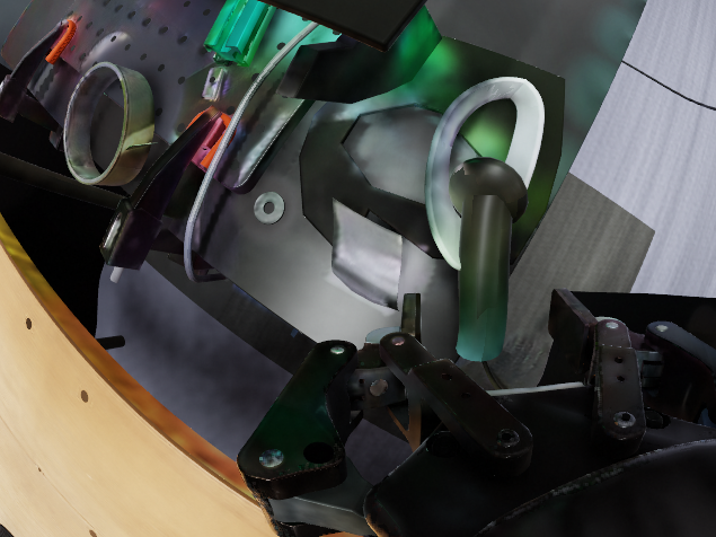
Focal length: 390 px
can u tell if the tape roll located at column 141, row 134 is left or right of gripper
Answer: Left, judging by the image.
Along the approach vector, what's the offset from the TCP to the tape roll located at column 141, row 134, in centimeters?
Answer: 5.0 centimeters.
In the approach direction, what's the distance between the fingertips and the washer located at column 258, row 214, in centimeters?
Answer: It's 5.1 centimeters.
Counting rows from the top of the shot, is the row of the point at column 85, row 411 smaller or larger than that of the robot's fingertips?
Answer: The row number is larger for the point at column 85, row 411.
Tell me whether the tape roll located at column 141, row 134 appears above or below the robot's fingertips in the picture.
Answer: In the picture, the tape roll located at column 141, row 134 is above the robot's fingertips.
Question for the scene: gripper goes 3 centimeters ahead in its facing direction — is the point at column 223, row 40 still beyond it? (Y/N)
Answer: Y
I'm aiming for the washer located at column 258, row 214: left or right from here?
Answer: I'm going with left.
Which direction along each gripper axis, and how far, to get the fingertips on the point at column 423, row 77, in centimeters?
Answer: Move 2.3 centimeters left, 11.2 centimeters up and 7.5 centimeters forward.
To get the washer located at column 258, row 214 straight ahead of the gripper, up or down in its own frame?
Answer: It's up.
